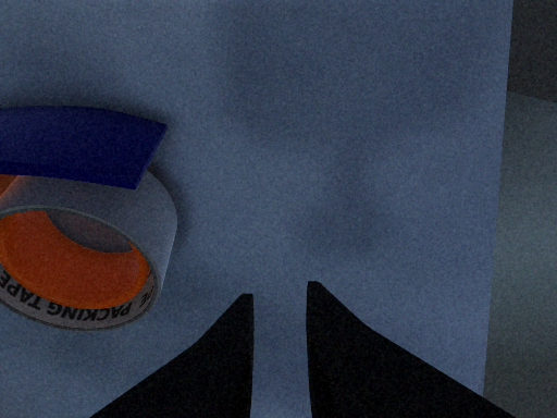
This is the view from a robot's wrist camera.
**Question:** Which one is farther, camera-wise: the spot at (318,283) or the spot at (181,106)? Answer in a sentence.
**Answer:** The spot at (181,106) sits farther back.

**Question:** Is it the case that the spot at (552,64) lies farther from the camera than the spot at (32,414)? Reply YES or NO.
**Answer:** YES

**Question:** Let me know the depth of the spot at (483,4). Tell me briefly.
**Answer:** About 168 millimetres from the camera.

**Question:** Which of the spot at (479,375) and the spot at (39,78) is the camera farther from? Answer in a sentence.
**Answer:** The spot at (479,375) is farther.

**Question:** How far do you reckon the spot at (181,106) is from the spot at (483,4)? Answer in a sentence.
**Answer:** My estimate is 135 millimetres.

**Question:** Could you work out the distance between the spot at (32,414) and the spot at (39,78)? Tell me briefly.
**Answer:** Estimated: 303 millimetres.

